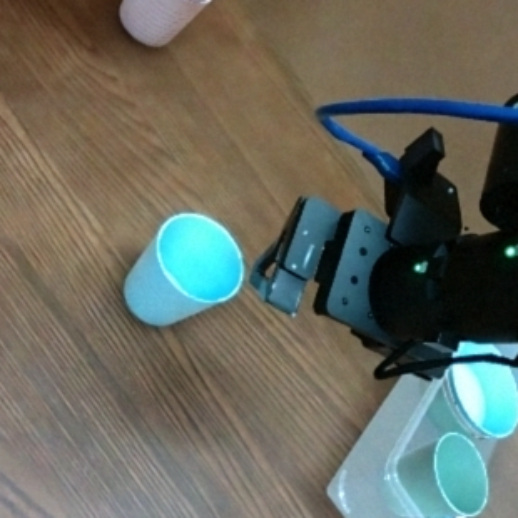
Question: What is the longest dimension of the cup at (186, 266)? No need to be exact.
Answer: ~4 inches

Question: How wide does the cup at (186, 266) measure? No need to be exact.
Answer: ~3 inches

